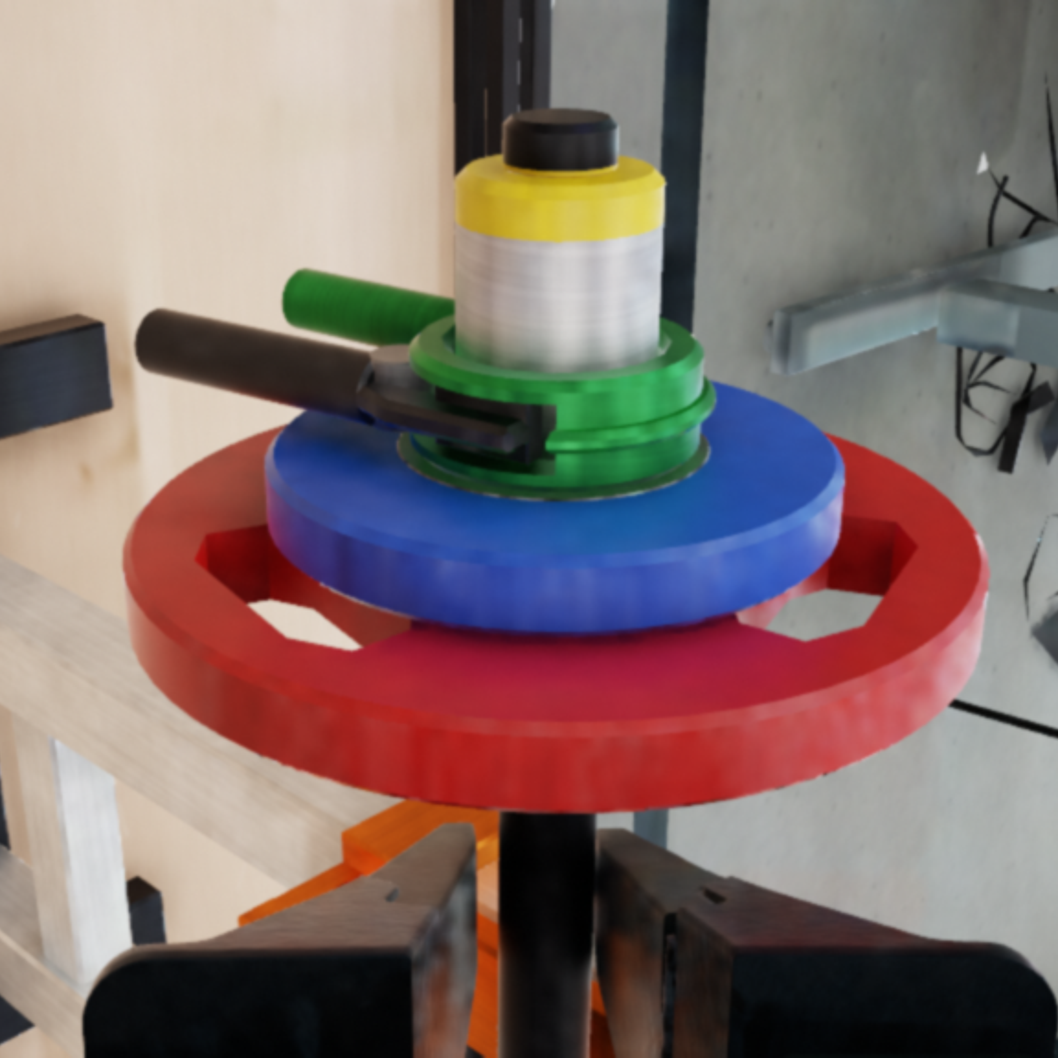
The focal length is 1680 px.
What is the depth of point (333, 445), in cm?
18.6
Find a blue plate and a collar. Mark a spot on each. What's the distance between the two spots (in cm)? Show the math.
Blue plate: pixel (720, 540), depth ≈ 16.2 cm
Collar: pixel (608, 414), depth ≈ 16.9 cm
Difference in the image plane ≈ 1.6 cm
Depth difference = 16.9 - 16.2 = 0.7 cm
Distance = sqrt(difference in the image plane^2 + depth difference^2) = sqrt(1.6^2 + 0.7^2) = 1.7 cm
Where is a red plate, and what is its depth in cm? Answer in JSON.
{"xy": [930, 566], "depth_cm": 17.8}
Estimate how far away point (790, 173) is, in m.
2.021
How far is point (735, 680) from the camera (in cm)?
15.4
